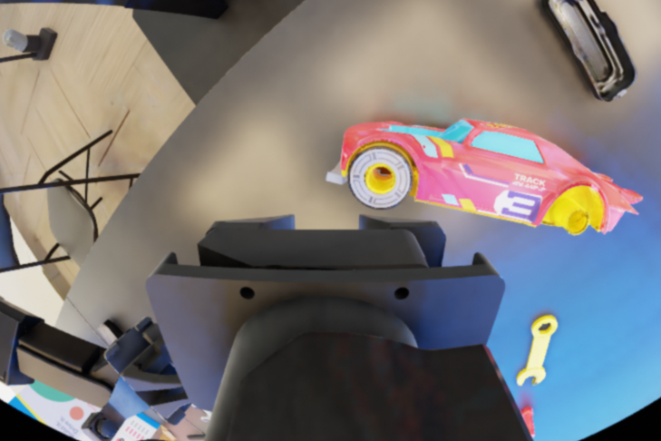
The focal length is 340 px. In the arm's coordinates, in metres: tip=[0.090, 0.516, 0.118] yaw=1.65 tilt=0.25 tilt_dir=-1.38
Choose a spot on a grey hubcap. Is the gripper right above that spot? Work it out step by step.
Grey hubcap: pixel (357, 171)
Spot straight below the gripper: (365, 157)
Offset right in the picture: about 0.010 m, ignoring height (the point only appears left of the landing spot because of the viewpoint)
Offset up in the picture: about 0.020 m, ignoring height (the point only appears below the landing spot because of the viewpoint)
Picture right, in the arm's axes = (cos(yaw), sin(yaw)) = (cos(1.65), sin(1.65)) = (-0.079, 0.997)
Picture up, in the arm's axes = (-sin(yaw), cos(yaw)) = (-0.997, -0.079)
Move = offset right * picture right + offset up * picture up = 0.010 * (-0.079, 0.997) + 0.020 * (-0.997, -0.079) = (-0.021, 0.008) m
Goal = tip + move = (0.090, 0.516) + (-0.021, 0.008) = (0.069, 0.524) m
Distance to move = sqrt((-0.021)^2 + 0.008^2) = 0.022 m
Lined up (within 0.02 m)? 0.022 >= 0.02, so no
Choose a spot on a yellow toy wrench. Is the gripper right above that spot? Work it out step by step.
Yellow toy wrench: pixel (531, 369)
Spot straight below the gripper: (365, 157)
Offset right in the picture: about 0.251 m
Offset up in the picture: about -0.270 m
Picture right, in the arm's axes = (cos(yaw), sin(yaw)) = (cos(1.65), sin(1.65)) = (-0.079, 0.997)
Picture up, in the arm's axes = (-sin(yaw), cos(yaw)) = (-0.997, -0.079)
Move = offset right * picture right + offset up * picture up = 0.251 * (-0.079, 0.997) + (-0.270) * (-0.997, -0.079) = (0.249, 0.272) m
Goal = tip + move = (0.090, 0.516) + (0.249, 0.272) = (0.339, 0.788) m
Distance to move = sqrt(0.249^2 + 0.272^2) = 0.369 m
Lined up (within 0.02 m)? 0.369 >= 0.02, so no
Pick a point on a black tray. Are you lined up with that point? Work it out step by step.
Black tray: pixel (600, 70)
Spot straight below the gripper: (365, 157)
Offset right in the picture: about 0.227 m
Offset up in the picture: about 0.108 m
Picture right, in the arm's axes = (cos(yaw), sin(yaw)) = (cos(1.65), sin(1.65)) = (-0.079, 0.997)
Picture up, in the arm's axes = (-sin(yaw), cos(yaw)) = (-0.997, -0.079)
Move = offset right * picture right + offset up * picture up = 0.227 * (-0.079, 0.997) + 0.108 * (-0.997, -0.079) = (-0.126, 0.218) m
Goal = tip + move = (0.090, 0.516) + (-0.126, 0.218) = (-0.036, 0.734) m
Distance to move = sqrt((-0.126)^2 + 0.218^2) = 0.252 m
Lined up (within 0.02 m)? 0.252 >= 0.02, so no
